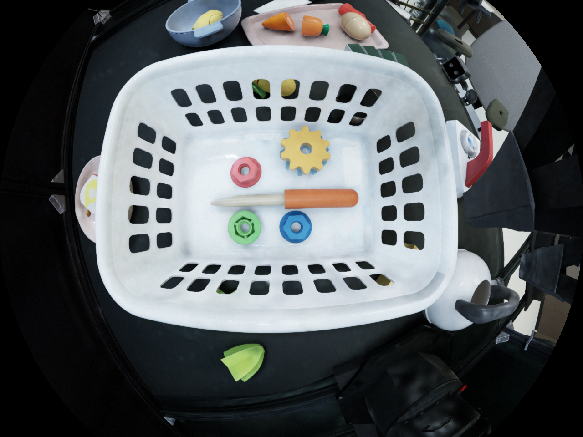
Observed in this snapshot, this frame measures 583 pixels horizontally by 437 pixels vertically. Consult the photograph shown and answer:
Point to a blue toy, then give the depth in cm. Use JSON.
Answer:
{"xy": [293, 238], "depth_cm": 20.2}

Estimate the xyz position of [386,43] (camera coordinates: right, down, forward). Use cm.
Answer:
(16.1, -29.6, 22.2)

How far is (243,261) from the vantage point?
0.666 ft

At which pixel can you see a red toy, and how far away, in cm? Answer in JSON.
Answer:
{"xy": [254, 179], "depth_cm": 20.8}

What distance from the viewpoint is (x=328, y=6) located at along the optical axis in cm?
22.1

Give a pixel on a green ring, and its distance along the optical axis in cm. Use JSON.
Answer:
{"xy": [235, 236], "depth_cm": 19.9}

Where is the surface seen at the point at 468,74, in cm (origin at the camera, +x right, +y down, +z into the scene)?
(32.8, -26.6, 19.8)

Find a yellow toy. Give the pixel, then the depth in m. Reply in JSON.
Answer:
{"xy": [304, 159], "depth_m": 0.198}

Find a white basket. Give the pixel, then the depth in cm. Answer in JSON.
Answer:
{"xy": [190, 205], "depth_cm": 21.0}

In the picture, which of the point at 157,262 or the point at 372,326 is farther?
the point at 372,326

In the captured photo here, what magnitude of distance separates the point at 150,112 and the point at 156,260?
14.0cm

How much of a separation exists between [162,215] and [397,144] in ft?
0.895

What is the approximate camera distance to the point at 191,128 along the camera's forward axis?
19.3 centimetres

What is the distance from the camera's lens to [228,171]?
21.2 centimetres

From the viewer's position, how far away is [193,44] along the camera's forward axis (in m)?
0.191

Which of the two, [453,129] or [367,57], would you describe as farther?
[453,129]

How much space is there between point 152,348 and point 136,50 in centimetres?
52.4

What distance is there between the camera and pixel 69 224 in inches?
7.14

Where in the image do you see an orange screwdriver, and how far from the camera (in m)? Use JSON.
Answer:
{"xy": [311, 196], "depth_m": 0.196}

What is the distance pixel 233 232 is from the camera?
19.9 cm

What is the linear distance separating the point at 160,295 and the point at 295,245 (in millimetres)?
143

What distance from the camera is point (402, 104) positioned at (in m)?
0.145

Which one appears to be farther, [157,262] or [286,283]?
[286,283]
